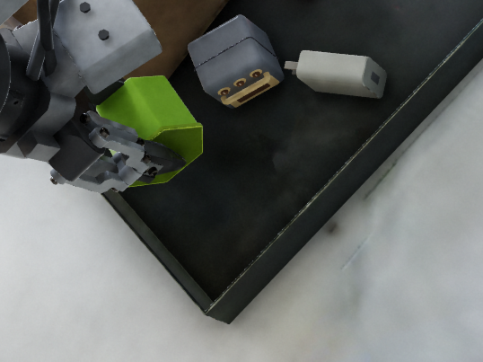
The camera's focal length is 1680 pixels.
1. Please report the distance between the lens and the white plug charger. Report lengths in inches. Roughly is fine. Tell me briefly.
From the viewpoint of this photo, the white plug charger is 40 inches away.
